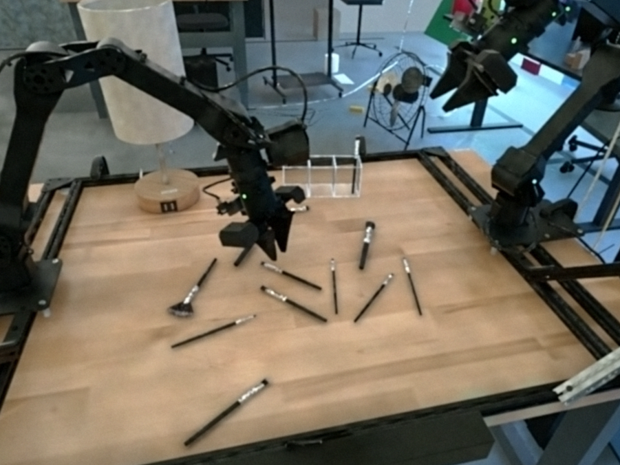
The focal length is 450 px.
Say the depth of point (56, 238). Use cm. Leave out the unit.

87.6

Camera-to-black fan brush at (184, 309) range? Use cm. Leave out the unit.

74.9

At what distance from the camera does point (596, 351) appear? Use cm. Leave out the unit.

68.6

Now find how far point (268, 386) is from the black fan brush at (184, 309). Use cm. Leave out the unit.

20.3

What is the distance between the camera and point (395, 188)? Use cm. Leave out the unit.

109.4

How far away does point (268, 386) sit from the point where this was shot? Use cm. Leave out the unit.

64.2

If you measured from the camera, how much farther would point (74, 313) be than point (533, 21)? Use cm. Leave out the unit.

11.7

